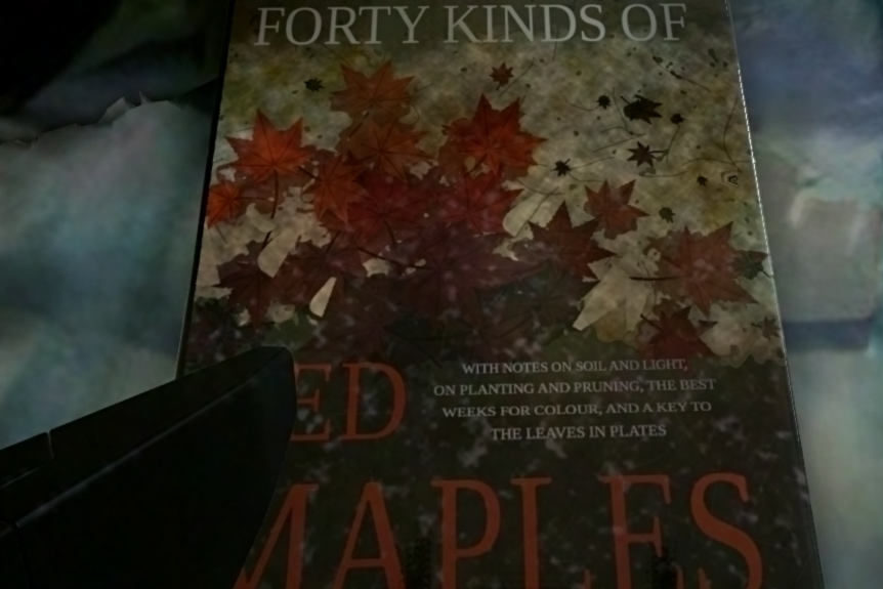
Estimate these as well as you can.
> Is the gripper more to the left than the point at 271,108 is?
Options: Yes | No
No
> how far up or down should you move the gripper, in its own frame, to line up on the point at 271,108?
0.013 m up
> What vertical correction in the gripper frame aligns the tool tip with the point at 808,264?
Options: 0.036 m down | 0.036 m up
0.036 m down
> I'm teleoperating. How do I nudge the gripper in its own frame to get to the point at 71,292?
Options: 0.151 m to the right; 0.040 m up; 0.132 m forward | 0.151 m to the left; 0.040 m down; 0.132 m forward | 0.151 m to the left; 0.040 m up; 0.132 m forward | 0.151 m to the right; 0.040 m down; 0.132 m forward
0.151 m to the left; 0.040 m down; 0.132 m forward
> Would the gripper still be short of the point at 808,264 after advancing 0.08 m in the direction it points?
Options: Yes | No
Yes
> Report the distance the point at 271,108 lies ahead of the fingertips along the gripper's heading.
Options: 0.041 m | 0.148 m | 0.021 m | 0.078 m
0.148 m
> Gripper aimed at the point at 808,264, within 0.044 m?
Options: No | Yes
No
